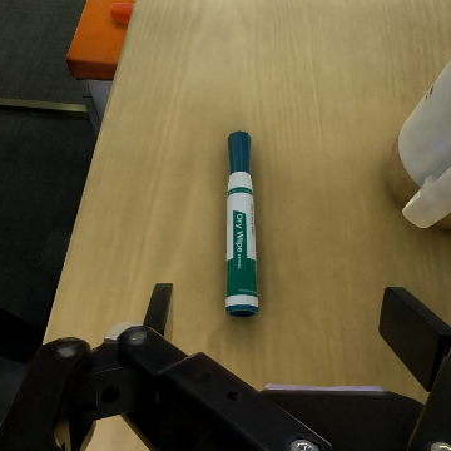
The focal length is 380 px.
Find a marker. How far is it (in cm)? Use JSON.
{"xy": [243, 291], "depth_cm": 22.2}
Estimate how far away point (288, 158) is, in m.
0.288
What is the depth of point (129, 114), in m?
0.303
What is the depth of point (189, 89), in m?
0.316
